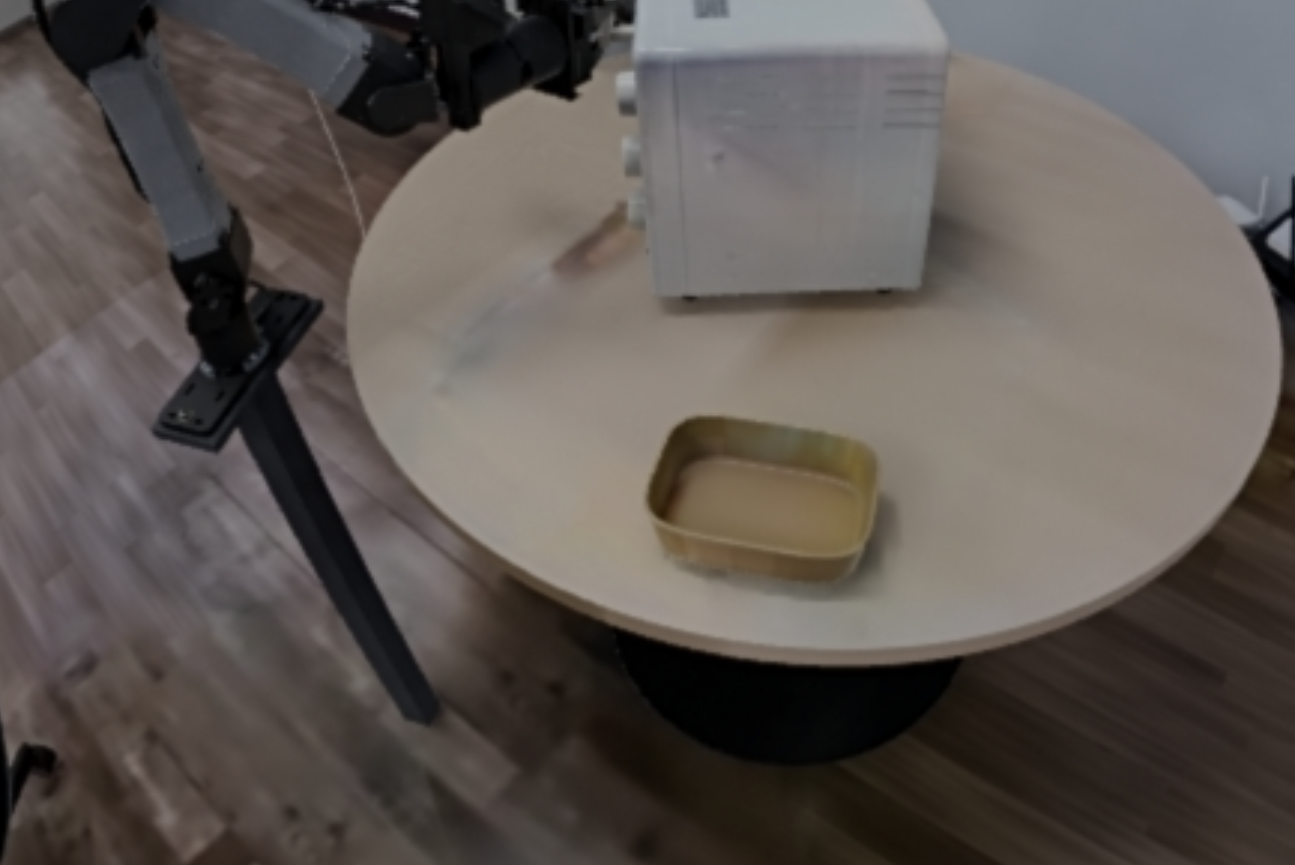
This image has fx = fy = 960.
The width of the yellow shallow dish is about 6.7 inches.
